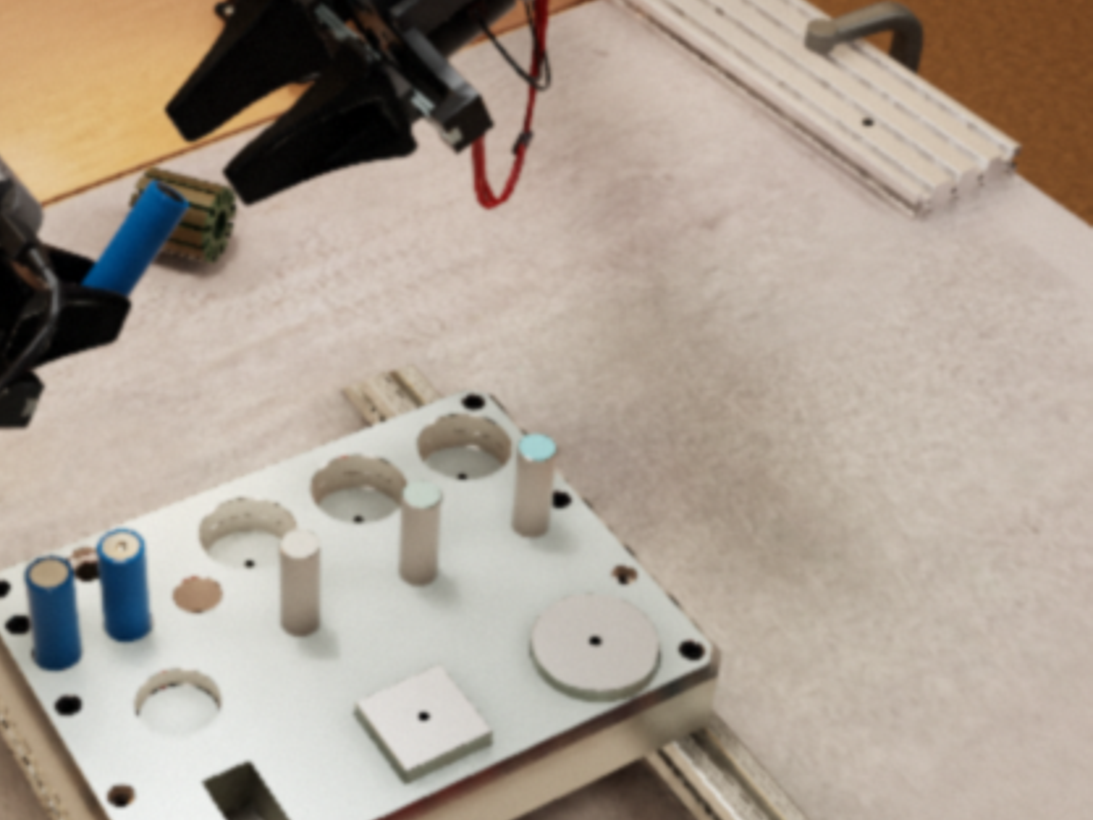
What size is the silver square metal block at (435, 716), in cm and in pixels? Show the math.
Physical size ≈ 3.9 cm
Edges: (375, 745), (469, 701)
Size in pixels = √((469 - 375)² + (745 - 701)²) = 104 px
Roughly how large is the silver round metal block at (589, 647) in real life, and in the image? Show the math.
Physical size ≈ 5.1 cm
Edges: (530, 647), (660, 647)
Size in pixels = 660 - 530 = 130 px
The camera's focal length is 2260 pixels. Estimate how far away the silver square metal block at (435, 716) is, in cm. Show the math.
Distance = focal length · physical size / size in pixels = 2260 · 3.9 / 104 = 84.8 cm
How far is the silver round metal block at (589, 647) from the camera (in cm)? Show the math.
Distance = focal length · physical size / size in pixels = 2260 · 5.1 / 130 = 88.7 cm
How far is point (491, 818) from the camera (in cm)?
85.7
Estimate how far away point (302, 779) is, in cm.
83.4
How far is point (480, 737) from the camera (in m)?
0.84
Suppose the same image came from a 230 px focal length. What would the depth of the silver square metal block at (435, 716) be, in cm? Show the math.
Distance = focal length · physical size / size in pixels = 230 · 3.9 / 104 = 8.6 cm
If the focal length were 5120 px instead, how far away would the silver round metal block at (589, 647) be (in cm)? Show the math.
Distance = focal length · physical size / size in pixels = 5120 · 5.1 / 130 = 200.9 cm
